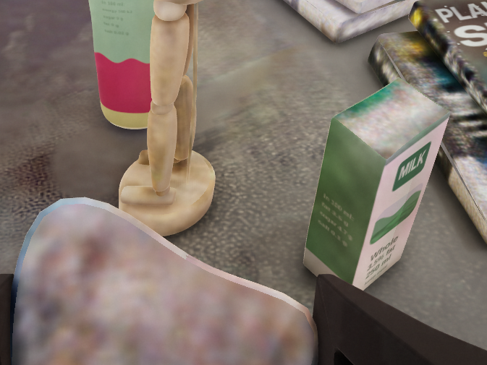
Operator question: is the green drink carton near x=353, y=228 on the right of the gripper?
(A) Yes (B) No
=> (A) Yes
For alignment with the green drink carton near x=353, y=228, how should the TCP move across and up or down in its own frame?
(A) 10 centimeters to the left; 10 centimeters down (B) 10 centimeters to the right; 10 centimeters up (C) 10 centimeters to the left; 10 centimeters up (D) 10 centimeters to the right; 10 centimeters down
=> (D) 10 centimeters to the right; 10 centimeters down
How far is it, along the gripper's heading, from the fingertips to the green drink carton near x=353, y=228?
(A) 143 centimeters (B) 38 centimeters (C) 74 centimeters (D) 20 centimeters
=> (D) 20 centimeters
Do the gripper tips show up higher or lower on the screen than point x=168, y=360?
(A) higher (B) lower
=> (A) higher
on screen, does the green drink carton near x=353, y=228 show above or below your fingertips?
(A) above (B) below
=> (A) above
